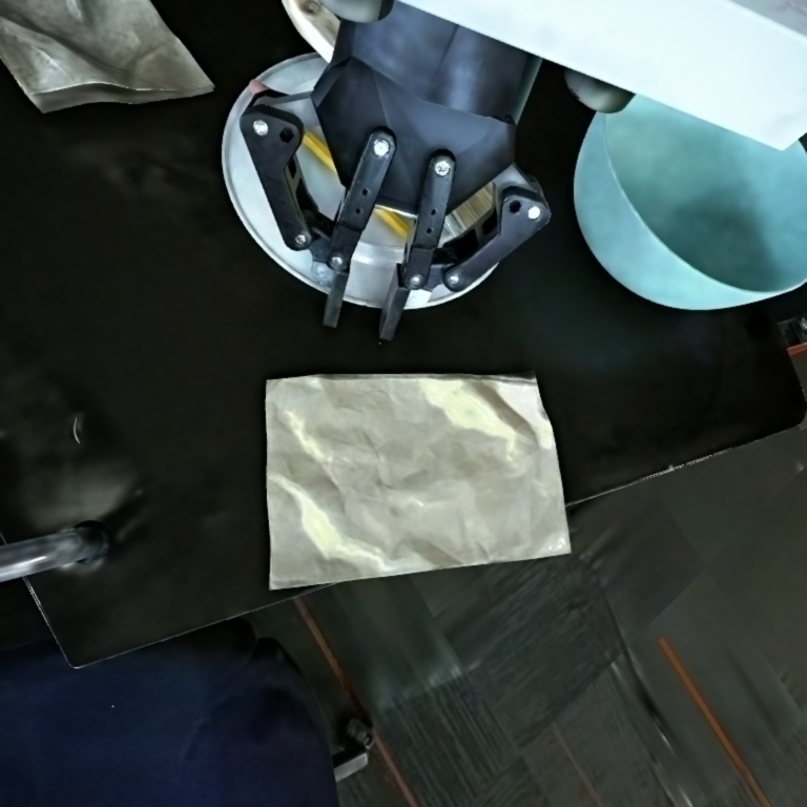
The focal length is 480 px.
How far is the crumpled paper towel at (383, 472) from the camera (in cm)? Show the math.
True size ≈ 16.4 cm
Edge pixels: (266, 485), (556, 453)
Size in the image = √((556 − 266)² + (485 − 453)²) = 292 px
Distance from the camera = focal length × true size / size in the image = 480 × 16.4 / 292 = 27.0 cm
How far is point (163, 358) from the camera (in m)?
0.243
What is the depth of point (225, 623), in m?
0.454
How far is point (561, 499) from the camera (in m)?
0.275
